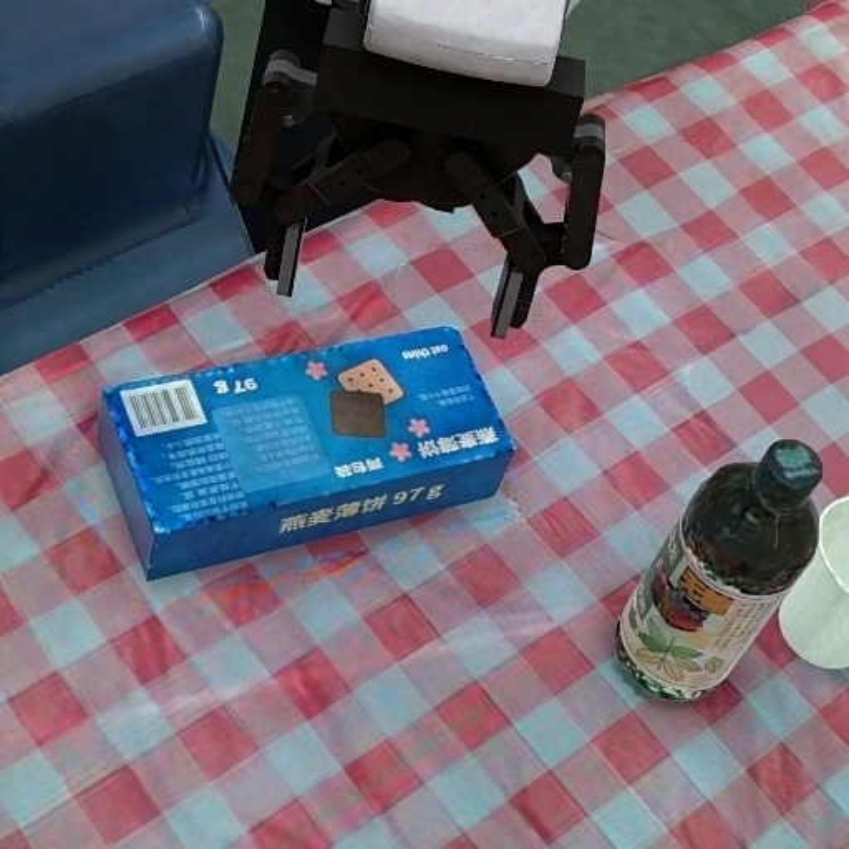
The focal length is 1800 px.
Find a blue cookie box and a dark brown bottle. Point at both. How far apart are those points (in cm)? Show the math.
Blue cookie box: at (377, 461), depth ~ 97.1 cm
Dark brown bottle: at (695, 586), depth ~ 89.1 cm
Offset across the image ~ 17.0 cm
Depth offset = 97.1 - 89.1 = 8.0 cm
Distance = sqrt(offset across the image**2 + depth offset**2) = sqrt(17.0**2 + 8.0**2) = 18.8 cm
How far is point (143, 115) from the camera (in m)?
1.187
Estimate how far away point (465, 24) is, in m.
0.586
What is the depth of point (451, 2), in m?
0.588
